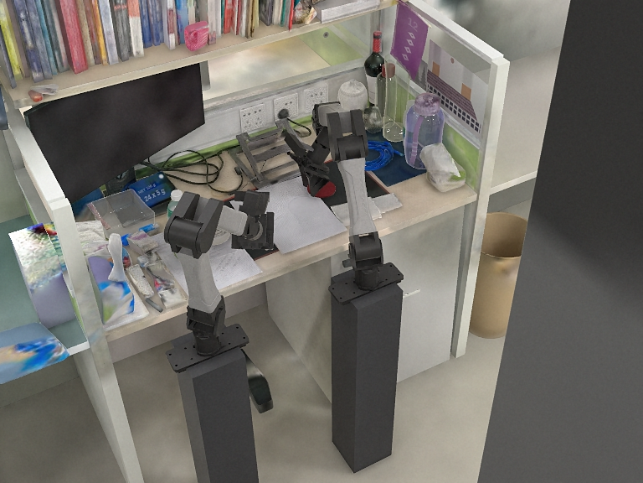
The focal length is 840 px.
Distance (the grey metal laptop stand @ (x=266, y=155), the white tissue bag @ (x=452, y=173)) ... 0.6 m.
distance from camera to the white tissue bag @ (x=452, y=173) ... 2.5 m.
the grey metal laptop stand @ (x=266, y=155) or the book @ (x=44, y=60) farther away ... The grey metal laptop stand.
